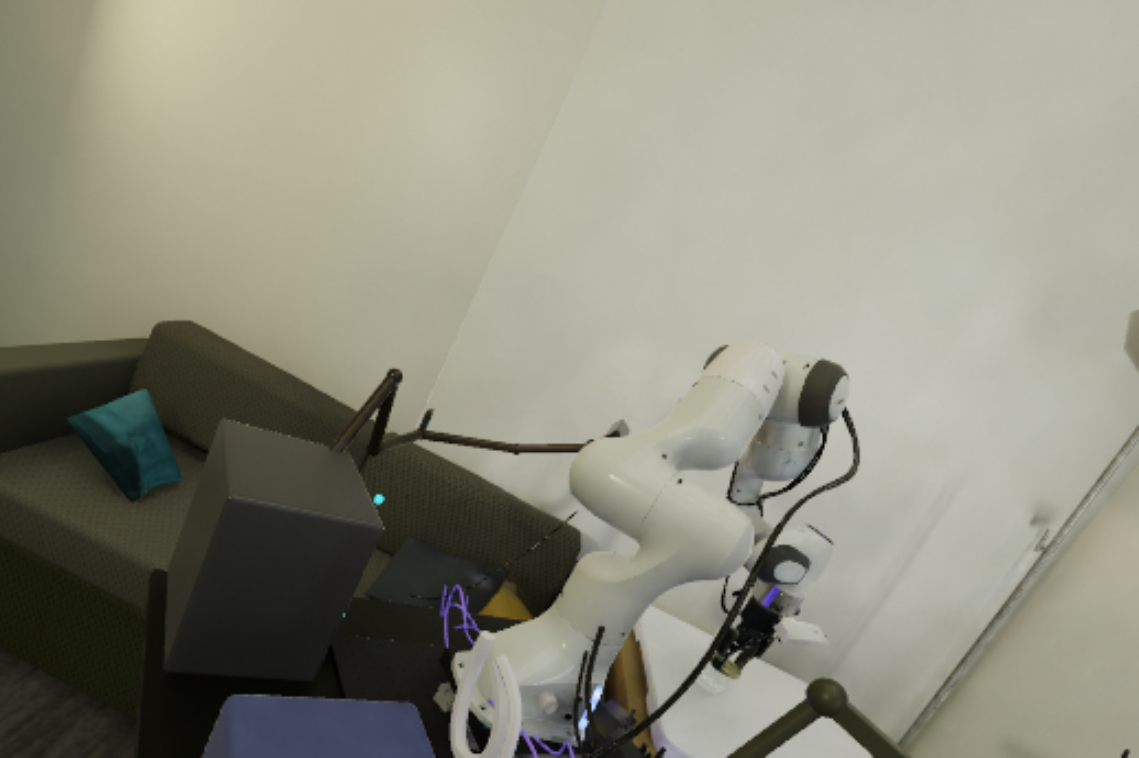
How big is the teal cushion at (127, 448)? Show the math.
True size ~ 23.5 cm
Edges: (107, 404), (146, 491)
Size in the image = sqrt((146 - 107)**2 + (491 - 404)**2) = 95 px
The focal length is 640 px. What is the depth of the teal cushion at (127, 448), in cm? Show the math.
Distance from the camera = focal length * true size / size in the image = 640 * 23.5 / 95 = 158.3 cm
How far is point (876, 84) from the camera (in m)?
1.593
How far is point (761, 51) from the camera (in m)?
1.613
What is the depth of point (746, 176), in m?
1.684
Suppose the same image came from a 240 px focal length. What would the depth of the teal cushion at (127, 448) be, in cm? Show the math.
Distance from the camera = focal length * true size / size in the image = 240 * 23.5 / 95 = 59.4 cm
